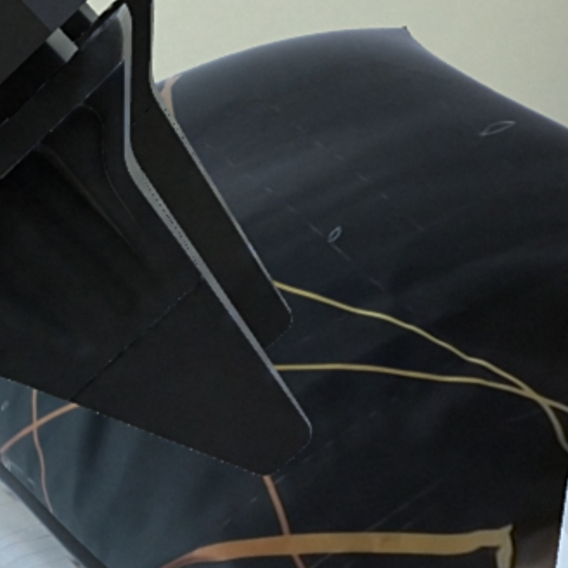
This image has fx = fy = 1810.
Input: When you look at this photo, can you tell me which of the two, point (x=477, y=219) or point (x=130, y=366), is positioned farther away from the camera that took it? Tell me briefly.
Output: Point (x=477, y=219), I'd say.
Input: Measure point (x=160, y=246) to point (x=132, y=132), straight line. Answer in millimetres. Tell me briefly.
Output: approx 94mm
Input: Which of these is closer to the viewer: point (x=160, y=246) or point (x=189, y=473)? Tell me briefly.
Output: That would be point (x=160, y=246).
